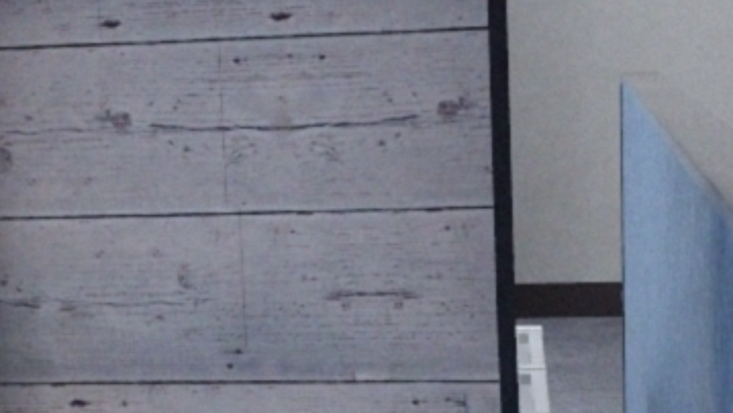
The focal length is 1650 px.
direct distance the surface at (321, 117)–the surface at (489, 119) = 10.1 centimetres.
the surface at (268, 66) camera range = 100.5 centimetres.
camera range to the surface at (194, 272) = 102.7 centimetres.
